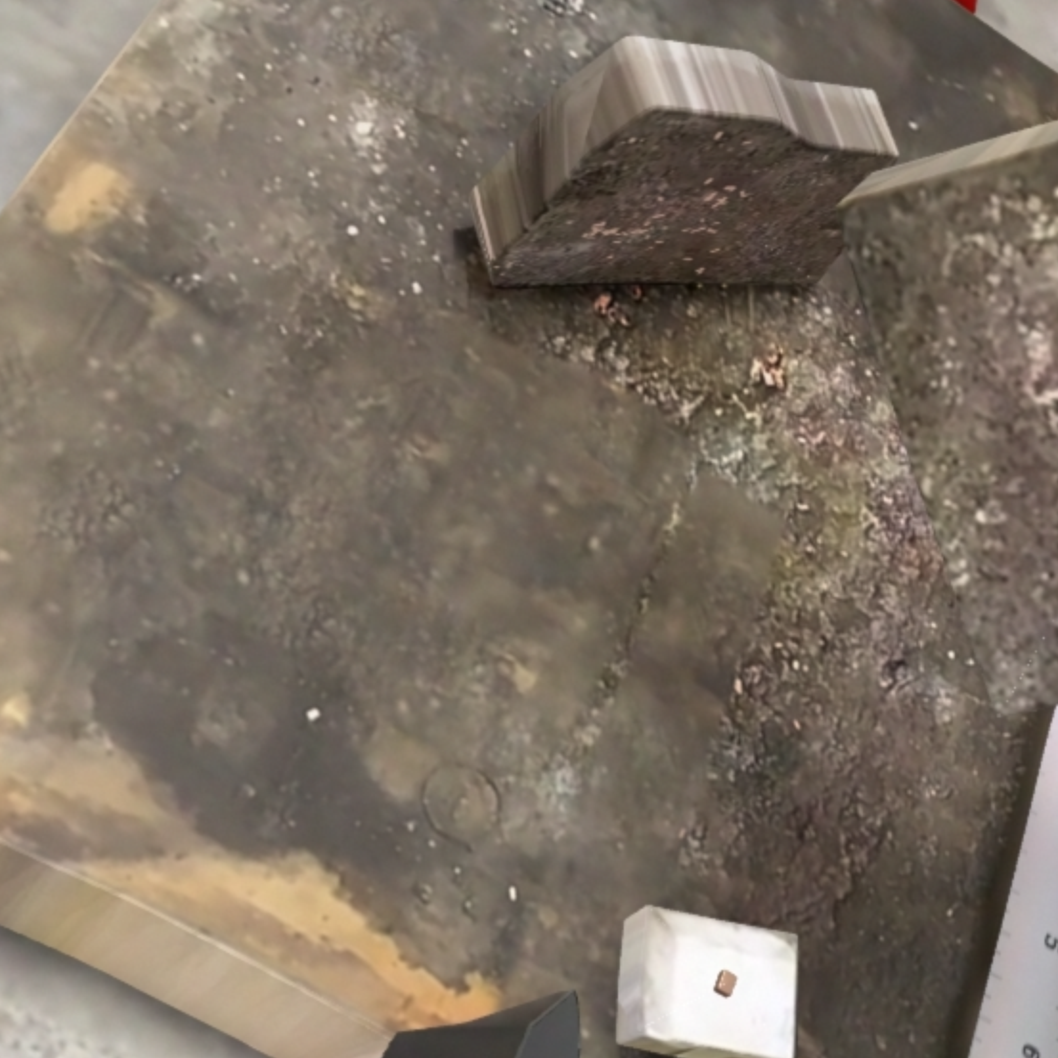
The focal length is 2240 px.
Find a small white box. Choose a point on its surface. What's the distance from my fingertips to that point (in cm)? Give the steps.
Where the fingertips would meet: pixel (907, 997), depth ~ 23.5 cm
Small white box: pixel (678, 1020), depth ~ 36.0 cm
Forward = object depth - fingertip depth = 36.0 - 23.5 = 12.5 cm
Right of the fingertips ~ -3.2 cm
Down from the fingertips ~ 1.9 cm
Total distance = sqrt(forward**2 + right**2 + down**2) = sqrt(12.5**2 + (-3.2)**2 + 1.9**2) = 13.0 cm
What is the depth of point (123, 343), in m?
0.36
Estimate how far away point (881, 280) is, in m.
0.30
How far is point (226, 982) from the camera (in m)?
0.34
